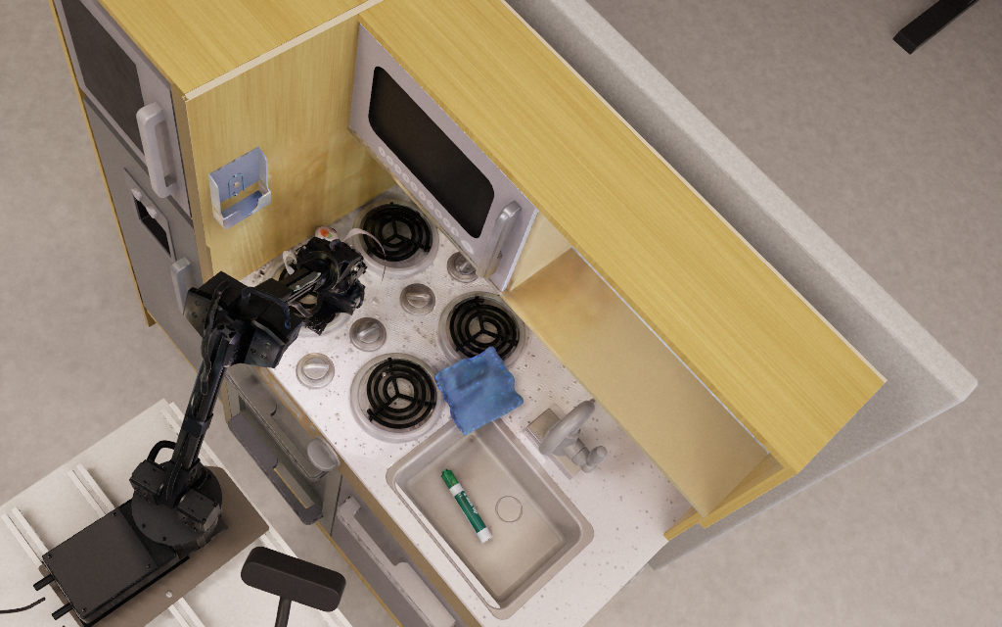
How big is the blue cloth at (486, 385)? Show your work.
Real size ≈ 10.4 cm
Endpoints: (449, 404), (511, 373)
Apparent size = √((511 − 449)² + (404 − 373)²) = 69 px
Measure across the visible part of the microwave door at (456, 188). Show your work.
Real size ≈ 30.4 cm
Endpoints: (354, 81), (519, 254)
Apparent size = √((519 − 354)² + (254 − 81)²) = 239 px
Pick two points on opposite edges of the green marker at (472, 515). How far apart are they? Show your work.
Real size ≈ 9.2 cm
Endpoints: (454, 485), (487, 540)
Apparent size = √((487 − 454)² + (540 − 485)²) = 64 px
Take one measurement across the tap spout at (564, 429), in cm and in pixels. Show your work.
Real size ≈ 9.3 cm
Endpoints: (541, 453), (592, 402)
Apparent size = √((592 − 541)² + (453 − 402)²) = 72 px
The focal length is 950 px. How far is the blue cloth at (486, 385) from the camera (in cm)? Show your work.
Distance from the camera = focal length × real size ÷ apparent size = 950 × 10.4 ÷ 69 = 143.2 cm
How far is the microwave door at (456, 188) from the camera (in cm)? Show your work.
Distance from the camera = focal length × real size ÷ apparent size = 950 × 30.4 ÷ 239 = 120.8 cm
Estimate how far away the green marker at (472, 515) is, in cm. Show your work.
Distance from the camera = focal length × real size ÷ apparent size = 950 × 9.2 ÷ 64 = 136.6 cm
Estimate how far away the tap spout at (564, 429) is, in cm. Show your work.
Distance from the camera = focal length × real size ÷ apparent size = 950 × 9.3 ÷ 72 = 122.7 cm
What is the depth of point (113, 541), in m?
1.093
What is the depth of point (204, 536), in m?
1.127
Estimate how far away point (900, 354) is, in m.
1.080
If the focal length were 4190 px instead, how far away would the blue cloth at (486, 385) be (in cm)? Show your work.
Distance from the camera = focal length × real size ÷ apparent size = 4190 × 10.4 ÷ 69 = 631.5 cm
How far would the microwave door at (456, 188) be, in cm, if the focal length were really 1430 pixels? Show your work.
Distance from the camera = focal length × real size ÷ apparent size = 1430 × 30.4 ÷ 239 = 181.9 cm
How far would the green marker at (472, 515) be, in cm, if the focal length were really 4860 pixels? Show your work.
Distance from the camera = focal length × real size ÷ apparent size = 4860 × 9.2 ÷ 64 = 698.6 cm
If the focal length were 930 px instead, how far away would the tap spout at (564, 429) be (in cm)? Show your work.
Distance from the camera = focal length × real size ÷ apparent size = 930 × 9.3 ÷ 72 = 120.1 cm
